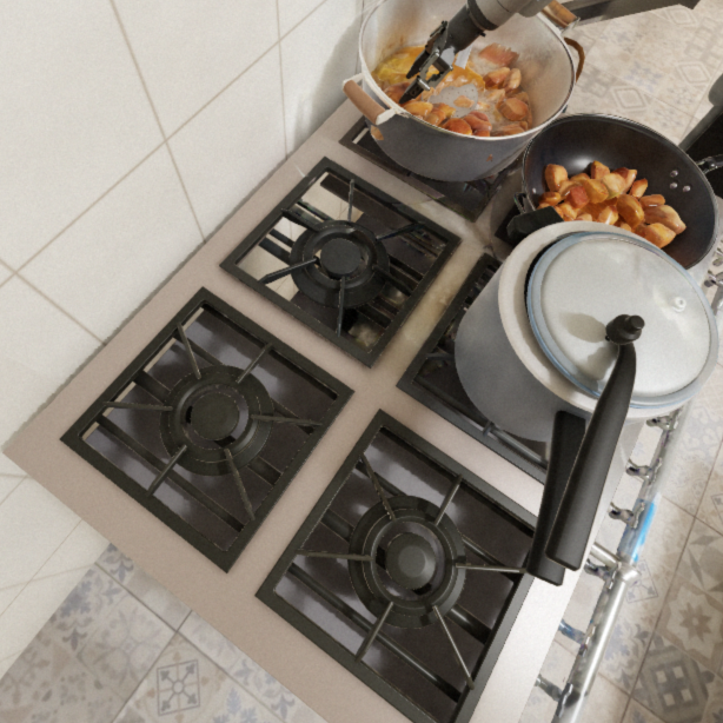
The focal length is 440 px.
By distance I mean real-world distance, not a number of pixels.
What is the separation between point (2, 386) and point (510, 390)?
0.659 metres

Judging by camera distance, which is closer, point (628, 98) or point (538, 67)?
point (538, 67)

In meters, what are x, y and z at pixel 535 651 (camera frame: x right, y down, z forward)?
(0.229, 0.383, 0.608)

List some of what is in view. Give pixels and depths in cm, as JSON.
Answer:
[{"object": "pressure cooker lid", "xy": [630, 355], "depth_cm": 46.3}, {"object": "black burner grate", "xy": [229, 267], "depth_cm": 71.5}]

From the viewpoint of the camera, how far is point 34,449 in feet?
1.987

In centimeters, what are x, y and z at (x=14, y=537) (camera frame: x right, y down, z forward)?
(-64.8, 32.7, 80.0)

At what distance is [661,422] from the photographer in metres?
0.772

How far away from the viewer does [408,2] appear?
792 millimetres

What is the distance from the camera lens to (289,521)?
0.619 metres

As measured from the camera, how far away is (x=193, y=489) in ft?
2.139

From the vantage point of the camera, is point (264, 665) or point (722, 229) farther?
point (722, 229)

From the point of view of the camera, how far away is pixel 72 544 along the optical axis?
3.430 ft

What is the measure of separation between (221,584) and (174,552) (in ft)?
0.251

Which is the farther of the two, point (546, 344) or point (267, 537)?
point (267, 537)

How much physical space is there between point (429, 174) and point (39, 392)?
73.1 centimetres

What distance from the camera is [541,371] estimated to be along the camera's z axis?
19.66 inches

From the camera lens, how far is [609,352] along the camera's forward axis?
0.484 meters

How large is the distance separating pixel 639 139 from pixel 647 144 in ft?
0.050
